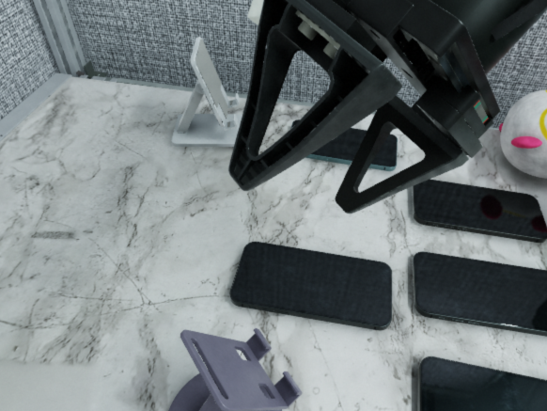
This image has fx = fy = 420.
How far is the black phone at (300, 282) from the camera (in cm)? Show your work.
Real size ≈ 14.5 cm
Edges: (236, 271), (391, 298)
Size in pixels = √((391 − 236)² + (298 − 271)²) = 157 px
Depth = focal length × real size / size in pixels = 420 × 14.5 / 157 = 38.8 cm
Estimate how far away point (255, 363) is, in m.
0.30
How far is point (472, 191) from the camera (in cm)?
49.6
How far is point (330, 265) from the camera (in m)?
0.41
